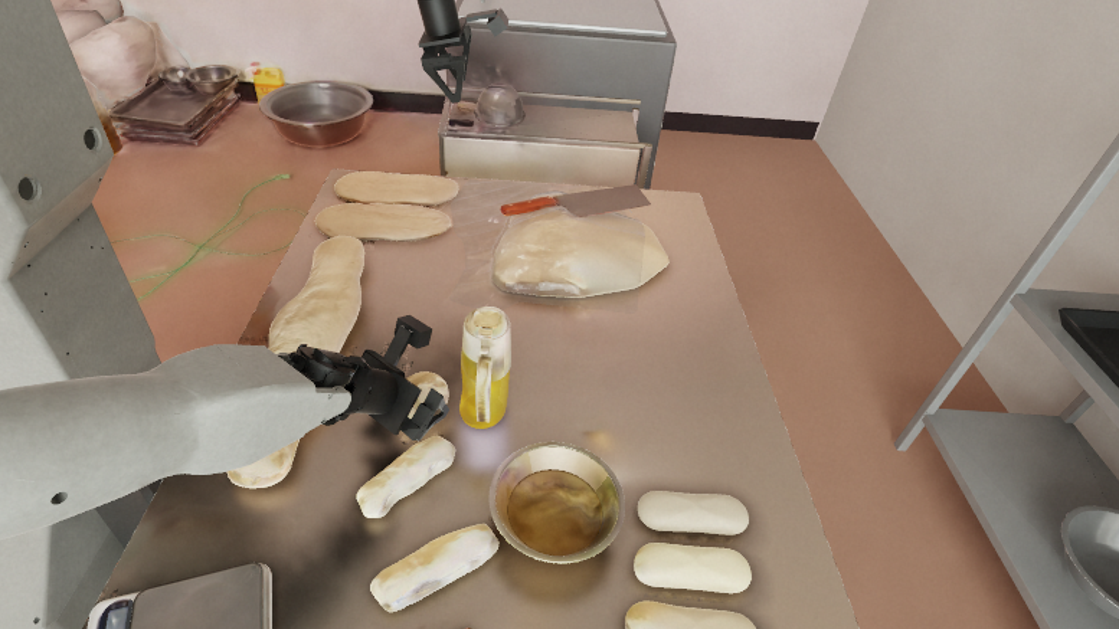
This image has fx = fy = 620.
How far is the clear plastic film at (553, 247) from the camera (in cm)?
119.2
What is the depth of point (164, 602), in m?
0.640
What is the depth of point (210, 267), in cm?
236.9
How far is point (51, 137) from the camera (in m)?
0.693
